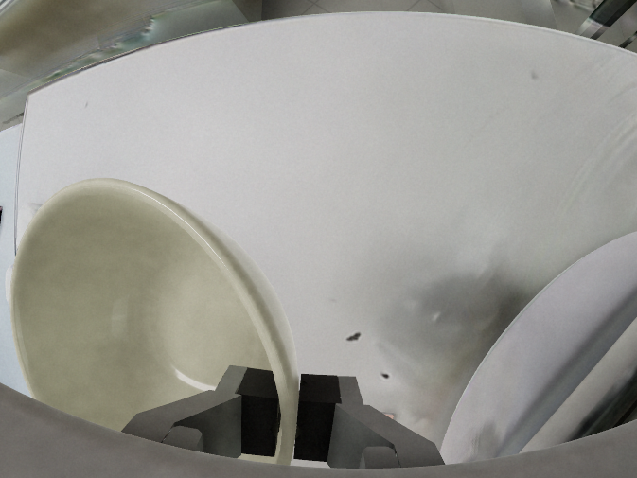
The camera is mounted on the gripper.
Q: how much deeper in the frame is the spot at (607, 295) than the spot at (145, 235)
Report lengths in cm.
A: ~5.5 centimetres
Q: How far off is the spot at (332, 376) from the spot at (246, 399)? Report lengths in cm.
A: ~2.4 centimetres
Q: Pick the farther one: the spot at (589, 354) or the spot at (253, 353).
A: the spot at (589, 354)
